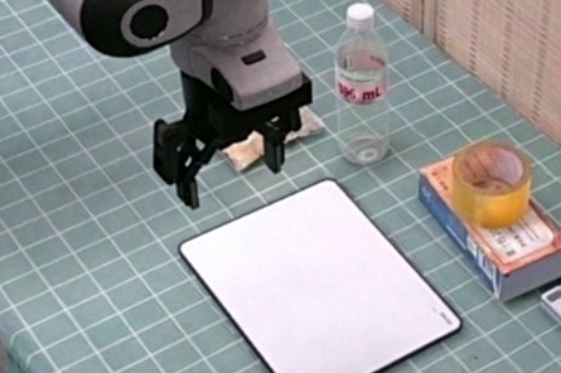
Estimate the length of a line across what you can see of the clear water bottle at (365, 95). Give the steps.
Actual size ~ 6.4 cm
Edges: (336, 96), (388, 95)
Size in the image = sqrt((388 - 336)**2 + (96 - 95)**2) = 52 px
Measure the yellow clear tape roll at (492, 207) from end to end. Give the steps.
Actual size ~ 11.0 cm
Edges: (489, 229), (492, 141)
Size in the image = sqrt((492 - 489)**2 + (229 - 141)**2) = 88 px
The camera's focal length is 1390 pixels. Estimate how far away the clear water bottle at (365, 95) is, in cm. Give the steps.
Depth = focal length * actual size / size in the image = 1390 * 6.4 / 52 = 171.1 cm
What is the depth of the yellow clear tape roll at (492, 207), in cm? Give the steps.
Depth = focal length * actual size / size in the image = 1390 * 11.0 / 88 = 173.8 cm
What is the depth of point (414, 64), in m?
1.930
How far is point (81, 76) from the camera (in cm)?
188.6
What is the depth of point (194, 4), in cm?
111.0
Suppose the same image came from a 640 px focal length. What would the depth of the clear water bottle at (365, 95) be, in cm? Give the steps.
Depth = focal length * actual size / size in the image = 640 * 6.4 / 52 = 78.8 cm
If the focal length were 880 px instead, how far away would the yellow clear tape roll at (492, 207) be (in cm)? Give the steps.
Depth = focal length * actual size / size in the image = 880 * 11.0 / 88 = 110.0 cm
